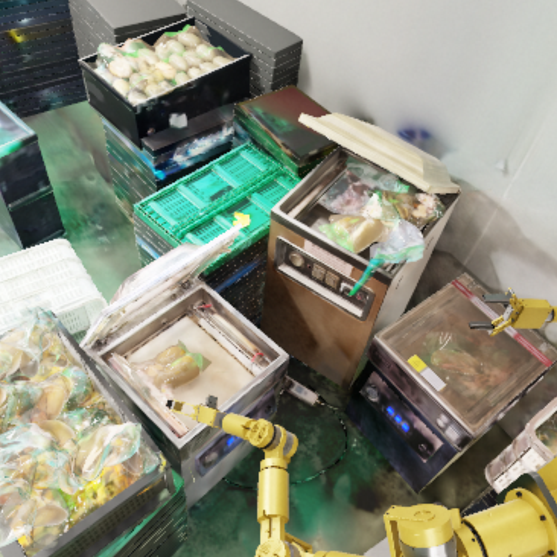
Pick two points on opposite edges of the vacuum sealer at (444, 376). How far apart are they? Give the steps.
Actual size ≈ 45.3 cm
Endpoints: (393, 322), (491, 426)
Size in pixels = √((491 − 393)² + (426 − 322)²) = 143 px
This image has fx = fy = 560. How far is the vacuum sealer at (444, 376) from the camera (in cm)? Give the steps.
Depth = focal length × actual size ÷ size in pixels = 560 × 45.3 ÷ 143 = 177.4 cm
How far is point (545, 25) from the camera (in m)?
1.58
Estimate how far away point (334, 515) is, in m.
2.17
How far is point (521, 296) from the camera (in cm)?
207.4
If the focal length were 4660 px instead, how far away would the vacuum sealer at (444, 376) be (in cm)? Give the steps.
Depth = focal length × actual size ÷ size in pixels = 4660 × 45.3 ÷ 143 = 1476.2 cm
